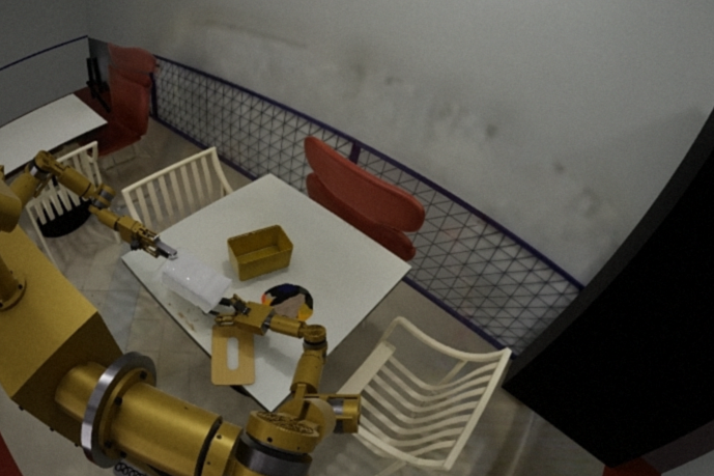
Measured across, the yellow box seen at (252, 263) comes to sixteen centimetres.
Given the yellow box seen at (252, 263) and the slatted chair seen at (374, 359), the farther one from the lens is the slatted chair.
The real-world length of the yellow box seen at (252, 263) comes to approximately twenty-two centimetres.
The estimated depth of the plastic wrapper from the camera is one hundred centimetres.
